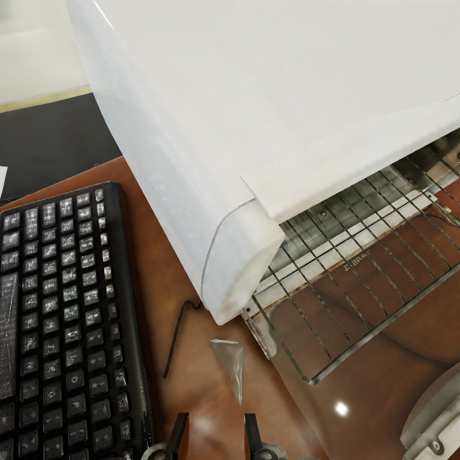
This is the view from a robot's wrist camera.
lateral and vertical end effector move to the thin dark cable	2.0 in to the left; 0.5 in up.
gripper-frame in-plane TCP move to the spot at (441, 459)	6.6 in to the right; 1.6 in down.
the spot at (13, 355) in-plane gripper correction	7.2 in to the left; 1.0 in up.
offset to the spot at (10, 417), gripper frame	6.6 in to the left; 0.7 in down; 1.9 in forward.
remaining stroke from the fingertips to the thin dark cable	3.1 in.
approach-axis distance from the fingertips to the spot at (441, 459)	1.4 in.
